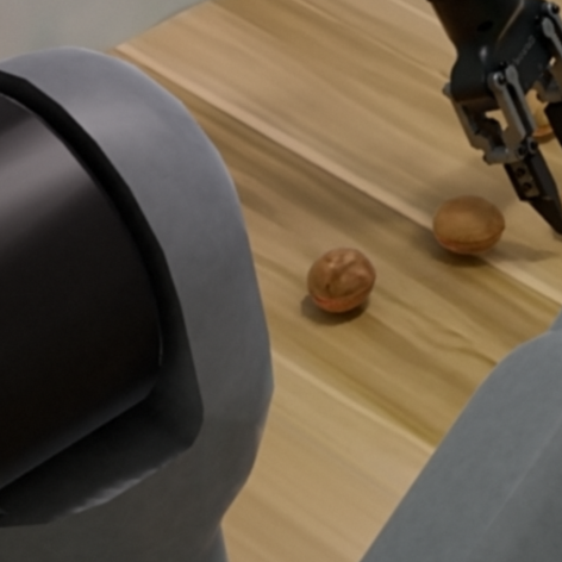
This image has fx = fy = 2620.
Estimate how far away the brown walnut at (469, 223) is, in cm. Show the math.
Real size ≈ 4.3 cm
Edge pixels: (432, 223), (504, 223)
Apparent size = 504 - 432 = 72 px
Distance = focal length * real size / apparent size = 2620 * 4.3 / 72 = 156.5 cm
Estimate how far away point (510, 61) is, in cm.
149.7
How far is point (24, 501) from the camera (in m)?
0.73
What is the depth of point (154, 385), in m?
0.75
